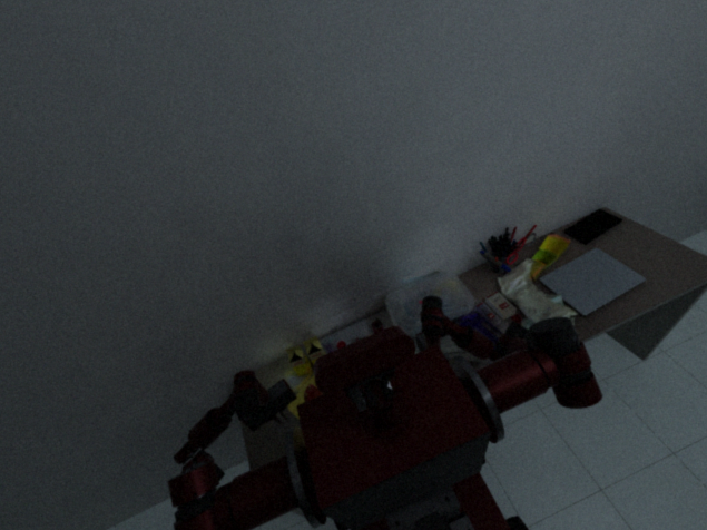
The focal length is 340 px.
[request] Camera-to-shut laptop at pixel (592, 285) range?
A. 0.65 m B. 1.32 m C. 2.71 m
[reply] B. 1.32 m
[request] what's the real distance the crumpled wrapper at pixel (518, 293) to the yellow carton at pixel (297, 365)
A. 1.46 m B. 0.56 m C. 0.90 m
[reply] C. 0.90 m
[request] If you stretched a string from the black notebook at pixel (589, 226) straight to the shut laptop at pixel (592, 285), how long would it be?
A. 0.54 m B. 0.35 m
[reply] B. 0.35 m
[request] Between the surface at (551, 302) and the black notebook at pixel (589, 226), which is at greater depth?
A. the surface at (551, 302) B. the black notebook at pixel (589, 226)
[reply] B. the black notebook at pixel (589, 226)
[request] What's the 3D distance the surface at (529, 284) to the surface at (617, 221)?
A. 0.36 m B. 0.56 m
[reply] B. 0.56 m
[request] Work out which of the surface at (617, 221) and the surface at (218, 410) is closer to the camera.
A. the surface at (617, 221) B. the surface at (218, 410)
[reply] B. the surface at (218, 410)
